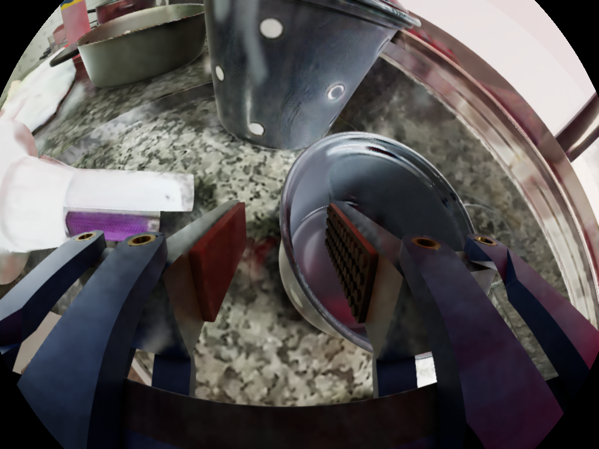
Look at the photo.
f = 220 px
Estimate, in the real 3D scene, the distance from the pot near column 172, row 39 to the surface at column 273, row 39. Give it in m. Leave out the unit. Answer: 0.179
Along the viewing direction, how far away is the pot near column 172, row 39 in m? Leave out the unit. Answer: 0.165
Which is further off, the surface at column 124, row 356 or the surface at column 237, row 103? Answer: surface at column 237, row 103
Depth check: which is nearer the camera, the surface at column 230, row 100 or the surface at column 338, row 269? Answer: surface at column 338, row 269
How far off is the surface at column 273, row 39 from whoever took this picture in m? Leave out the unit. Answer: 0.100
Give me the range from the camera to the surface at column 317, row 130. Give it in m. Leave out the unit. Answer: 0.193
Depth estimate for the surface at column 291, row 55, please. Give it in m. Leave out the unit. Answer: 0.110
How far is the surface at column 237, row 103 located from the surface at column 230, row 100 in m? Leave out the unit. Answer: 0.009
